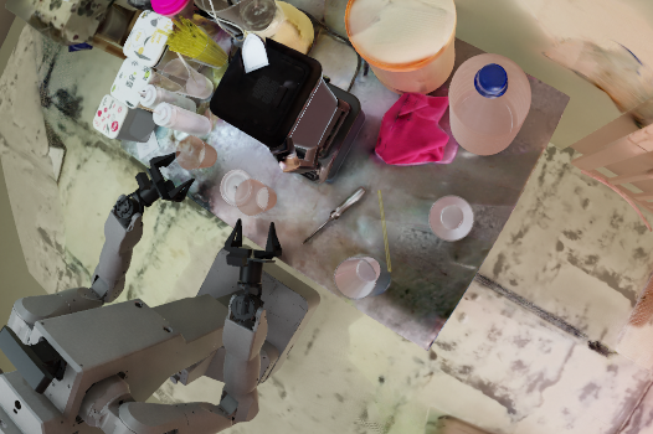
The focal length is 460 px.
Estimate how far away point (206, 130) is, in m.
1.253
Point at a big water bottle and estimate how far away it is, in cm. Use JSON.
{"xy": [493, 129], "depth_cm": 84.0}
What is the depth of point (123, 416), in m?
0.889
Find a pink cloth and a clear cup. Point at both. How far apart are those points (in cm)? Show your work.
Pink cloth: pixel (411, 117), depth ≈ 108.1 cm
Clear cup: pixel (196, 87), depth ≈ 118.2 cm
Difference in the image plane ≈ 56.0 cm
Depth difference = 118.2 - 108.1 = 10.1 cm
Straight-line distance = √(difference in the image plane² + depth difference²) = √(56.0² + 10.1²) = 56.9 cm
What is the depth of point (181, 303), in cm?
153.4
